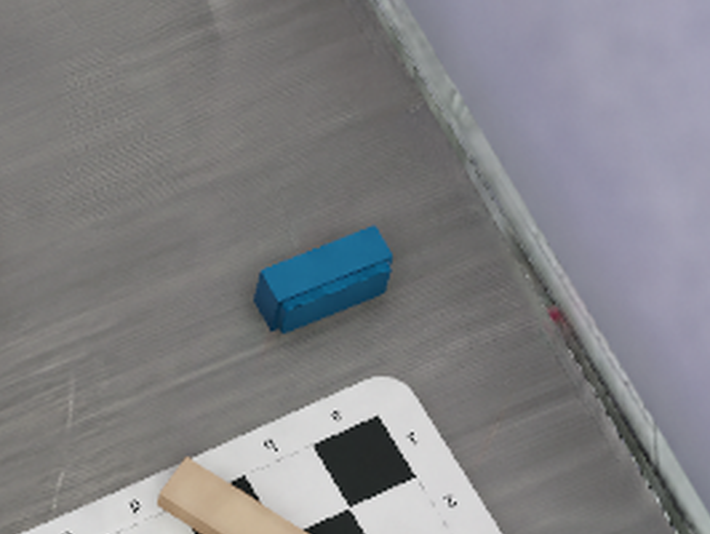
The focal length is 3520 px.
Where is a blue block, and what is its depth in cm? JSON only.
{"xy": [329, 271], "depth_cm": 171.8}
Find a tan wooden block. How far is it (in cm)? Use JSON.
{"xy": [265, 527], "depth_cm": 166.8}
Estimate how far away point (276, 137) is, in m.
1.79
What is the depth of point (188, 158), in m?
1.78
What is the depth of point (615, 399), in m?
1.78
